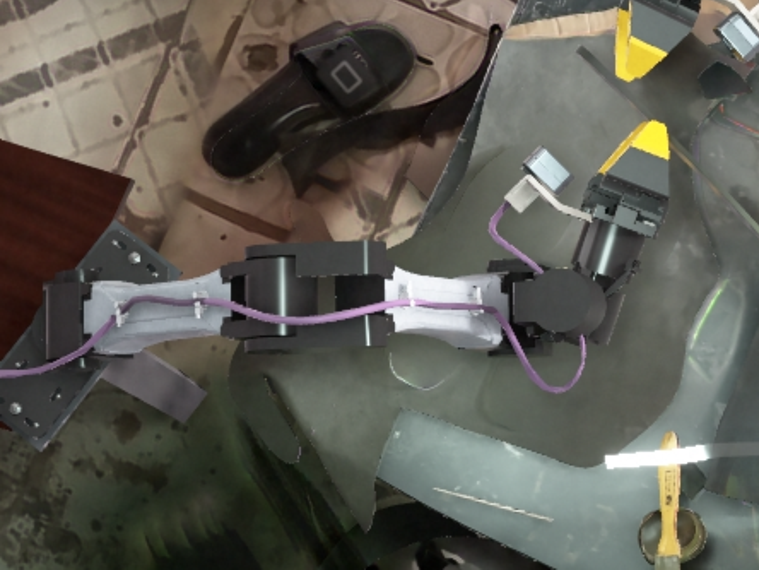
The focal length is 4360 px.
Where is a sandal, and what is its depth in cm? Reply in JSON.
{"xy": [378, 52], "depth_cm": 486.3}
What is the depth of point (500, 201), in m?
4.054
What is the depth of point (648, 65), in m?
3.838
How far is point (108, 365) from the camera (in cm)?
403.2
